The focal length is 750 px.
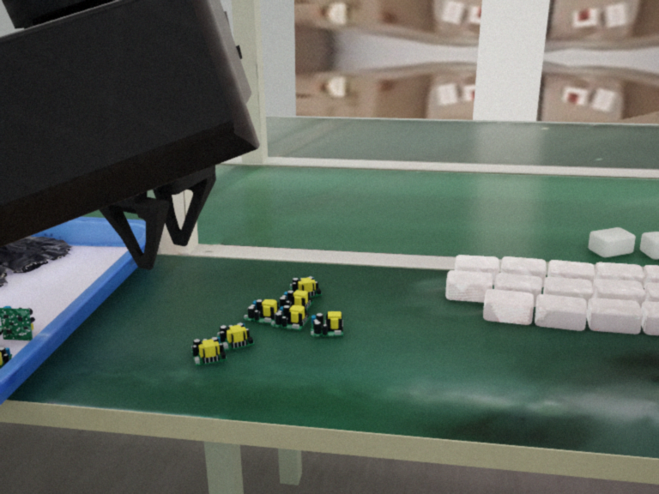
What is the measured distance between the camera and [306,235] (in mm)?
1081

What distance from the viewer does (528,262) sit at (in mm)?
920

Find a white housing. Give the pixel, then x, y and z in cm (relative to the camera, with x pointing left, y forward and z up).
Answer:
[553, 308], at (-24.1, 80.9, -6.6)

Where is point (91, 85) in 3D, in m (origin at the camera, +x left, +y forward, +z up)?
(0.102, 0.322, 0.069)

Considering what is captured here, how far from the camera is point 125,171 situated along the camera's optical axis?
34.1 centimetres

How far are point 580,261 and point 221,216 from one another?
1.730ft

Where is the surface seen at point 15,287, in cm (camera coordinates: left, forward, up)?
(38.4, 92.2, -5.0)

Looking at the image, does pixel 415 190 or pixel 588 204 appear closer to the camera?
pixel 588 204

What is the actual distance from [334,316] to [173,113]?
1.629 ft

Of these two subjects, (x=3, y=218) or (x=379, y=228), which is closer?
(x=3, y=218)

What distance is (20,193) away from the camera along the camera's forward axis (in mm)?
321

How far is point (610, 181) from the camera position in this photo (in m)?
1.280

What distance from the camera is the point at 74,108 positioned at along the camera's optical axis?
0.322 metres

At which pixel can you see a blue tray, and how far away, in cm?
(15, 364), 69.4 cm

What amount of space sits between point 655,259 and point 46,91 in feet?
2.833

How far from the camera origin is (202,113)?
0.341m

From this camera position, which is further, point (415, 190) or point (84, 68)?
point (415, 190)

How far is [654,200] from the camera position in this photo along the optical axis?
3.905 ft

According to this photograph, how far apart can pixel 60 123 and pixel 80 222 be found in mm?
748

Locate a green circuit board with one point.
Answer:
(200, 357)
